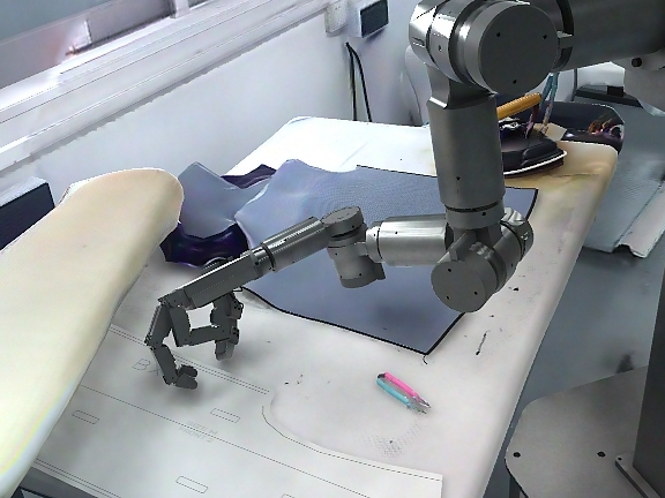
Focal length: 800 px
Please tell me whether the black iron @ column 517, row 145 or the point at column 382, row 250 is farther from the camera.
black iron @ column 517, row 145
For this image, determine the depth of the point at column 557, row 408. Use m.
1.494
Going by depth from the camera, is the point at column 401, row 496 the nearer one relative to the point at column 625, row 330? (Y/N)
Y
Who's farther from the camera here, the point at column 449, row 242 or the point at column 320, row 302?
point at column 320, row 302
